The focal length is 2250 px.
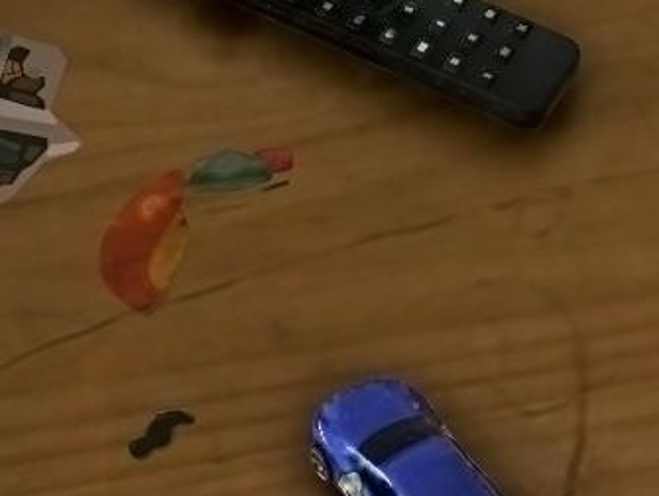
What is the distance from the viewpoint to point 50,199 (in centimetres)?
68.1

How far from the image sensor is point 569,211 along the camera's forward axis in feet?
2.23

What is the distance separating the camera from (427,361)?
25.42 inches

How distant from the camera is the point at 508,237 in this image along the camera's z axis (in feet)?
2.21

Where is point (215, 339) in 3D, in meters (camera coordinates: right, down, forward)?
(-0.033, 0.026, 0.650)

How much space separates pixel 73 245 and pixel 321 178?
78mm

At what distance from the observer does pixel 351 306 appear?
657mm

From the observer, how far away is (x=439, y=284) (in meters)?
0.66

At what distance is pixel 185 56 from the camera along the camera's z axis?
2.351 feet

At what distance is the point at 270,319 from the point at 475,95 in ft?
0.32

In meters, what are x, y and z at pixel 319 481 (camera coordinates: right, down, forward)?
(-0.003, 0.064, 0.621)

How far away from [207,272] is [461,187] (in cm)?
8.2

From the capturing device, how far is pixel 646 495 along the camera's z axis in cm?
61.8

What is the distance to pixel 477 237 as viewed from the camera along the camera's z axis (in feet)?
2.21

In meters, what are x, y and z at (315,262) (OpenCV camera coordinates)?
(-0.004, 0.004, 0.667)
